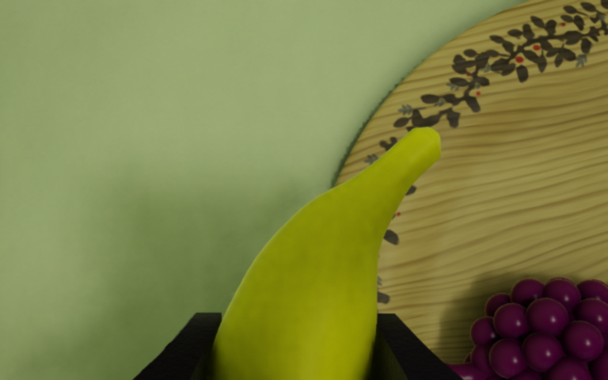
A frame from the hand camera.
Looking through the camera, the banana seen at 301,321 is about 11.4 cm away.
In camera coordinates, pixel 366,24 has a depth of 29.6 cm.
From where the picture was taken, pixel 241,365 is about 11.3 cm away.
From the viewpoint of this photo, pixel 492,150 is 27.7 cm away.
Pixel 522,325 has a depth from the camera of 22.0 cm.
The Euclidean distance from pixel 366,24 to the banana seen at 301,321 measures 21.5 cm.
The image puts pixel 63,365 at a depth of 27.7 cm.
